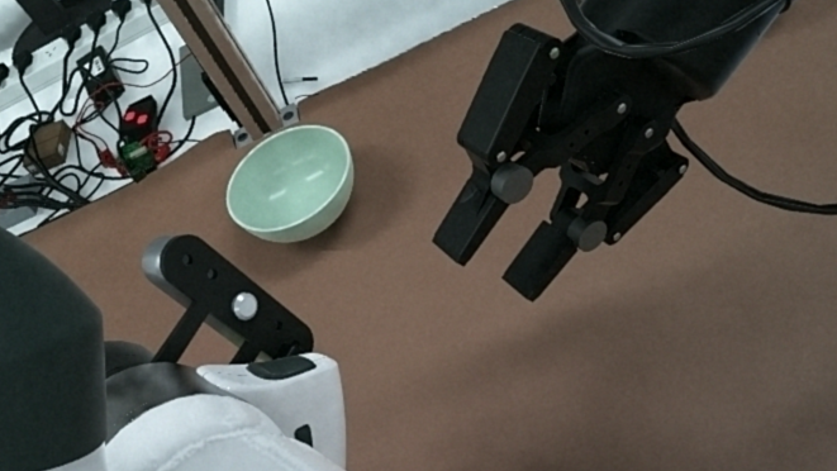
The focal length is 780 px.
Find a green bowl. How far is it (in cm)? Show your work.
Location: (317, 177)
Edge pixels: (248, 230), (341, 136)
Size in pixels = √((341 − 248)² + (230 − 136)²) = 132 px
True size ≈ 13.4 cm
Depth = focal length × true size ÷ size in pixels = 780 × 13.4 ÷ 132 = 79.2 cm
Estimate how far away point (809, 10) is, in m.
0.70
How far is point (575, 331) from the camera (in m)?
0.61
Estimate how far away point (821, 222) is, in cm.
58.4
